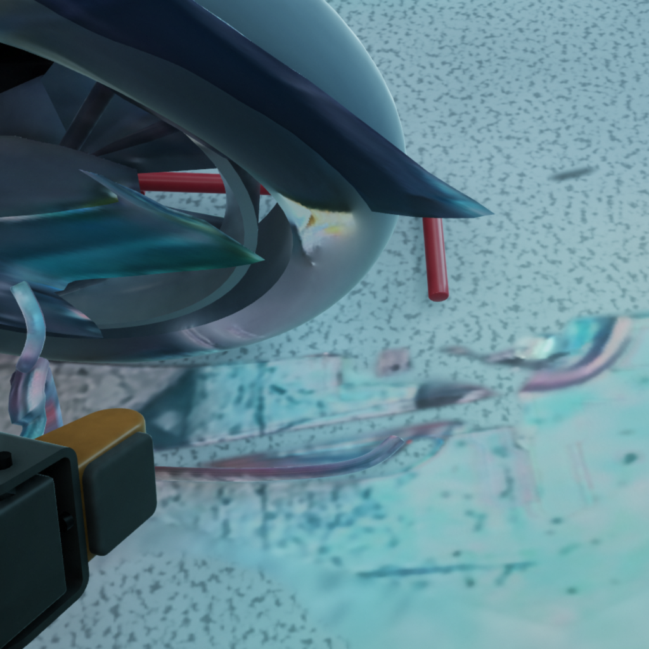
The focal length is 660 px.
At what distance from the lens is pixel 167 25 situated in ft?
1.171

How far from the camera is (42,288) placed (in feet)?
1.667

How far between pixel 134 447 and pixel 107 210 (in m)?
0.317

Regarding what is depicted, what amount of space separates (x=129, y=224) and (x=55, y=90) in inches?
6.33

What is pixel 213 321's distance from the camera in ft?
2.417

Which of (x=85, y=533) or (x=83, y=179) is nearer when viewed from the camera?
(x=85, y=533)

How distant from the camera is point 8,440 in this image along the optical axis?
0.135 m

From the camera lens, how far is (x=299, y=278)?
62.6 centimetres

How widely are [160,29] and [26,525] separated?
0.313m

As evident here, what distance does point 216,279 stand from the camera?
67.6cm

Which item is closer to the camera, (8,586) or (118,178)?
(8,586)

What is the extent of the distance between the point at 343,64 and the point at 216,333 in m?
0.389

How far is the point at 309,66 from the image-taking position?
415 mm

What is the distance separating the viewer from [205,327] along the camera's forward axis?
0.747m

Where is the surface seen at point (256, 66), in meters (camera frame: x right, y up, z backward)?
(-0.039, 0.147, -0.375)

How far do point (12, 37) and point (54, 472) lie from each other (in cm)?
34.9

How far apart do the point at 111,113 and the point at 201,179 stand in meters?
0.404

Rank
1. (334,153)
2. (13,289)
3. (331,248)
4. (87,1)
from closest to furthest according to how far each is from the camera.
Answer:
1. (87,1)
2. (334,153)
3. (13,289)
4. (331,248)

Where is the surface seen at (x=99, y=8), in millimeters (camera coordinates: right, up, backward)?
(-121, 170, -354)

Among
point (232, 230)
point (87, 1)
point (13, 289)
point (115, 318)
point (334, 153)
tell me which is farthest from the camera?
point (115, 318)

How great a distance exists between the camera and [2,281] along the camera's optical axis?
50.0cm

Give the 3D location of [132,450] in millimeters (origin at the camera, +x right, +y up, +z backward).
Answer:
(-43, -29, -148)

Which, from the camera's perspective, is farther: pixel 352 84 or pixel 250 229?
pixel 250 229
